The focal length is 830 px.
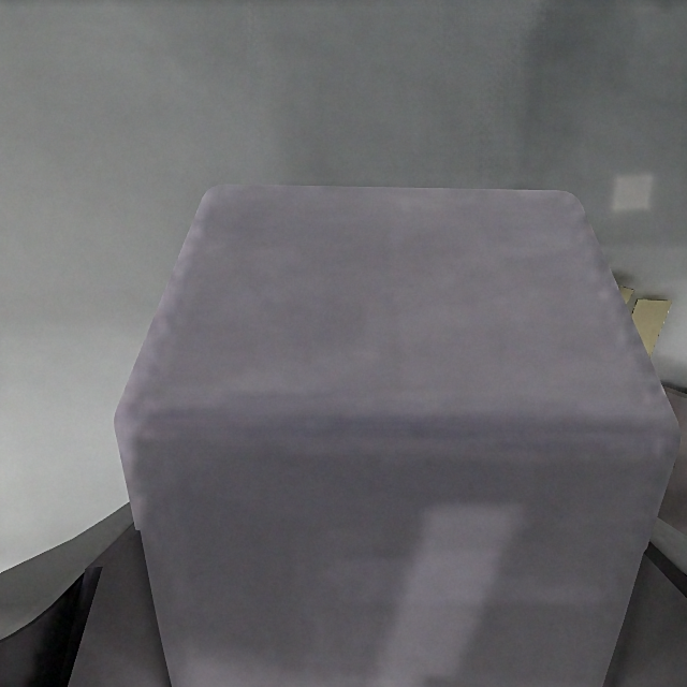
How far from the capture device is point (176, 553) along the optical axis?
0.361ft

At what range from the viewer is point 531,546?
10.7 cm

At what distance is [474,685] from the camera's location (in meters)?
0.125

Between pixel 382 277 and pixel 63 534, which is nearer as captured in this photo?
pixel 382 277

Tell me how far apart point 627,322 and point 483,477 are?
3.2cm

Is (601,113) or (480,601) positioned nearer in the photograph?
(480,601)

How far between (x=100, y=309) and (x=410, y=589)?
18.4 centimetres

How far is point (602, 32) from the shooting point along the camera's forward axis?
22.1 centimetres

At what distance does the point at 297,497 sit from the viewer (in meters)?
0.103

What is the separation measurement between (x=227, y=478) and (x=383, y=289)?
3.6 centimetres

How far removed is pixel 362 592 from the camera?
0.372 ft

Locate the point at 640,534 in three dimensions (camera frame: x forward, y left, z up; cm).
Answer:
(10.5, -3.8, -2.4)

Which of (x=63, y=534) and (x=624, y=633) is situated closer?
(x=624, y=633)

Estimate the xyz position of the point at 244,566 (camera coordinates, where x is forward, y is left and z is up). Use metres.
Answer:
(0.111, 0.013, -0.030)

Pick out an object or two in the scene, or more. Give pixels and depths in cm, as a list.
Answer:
- white foam block [465, 450]: 9.8 cm

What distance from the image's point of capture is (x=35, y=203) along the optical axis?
0.244 meters

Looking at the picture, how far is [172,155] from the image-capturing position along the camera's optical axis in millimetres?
237

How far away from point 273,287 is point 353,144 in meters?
0.127
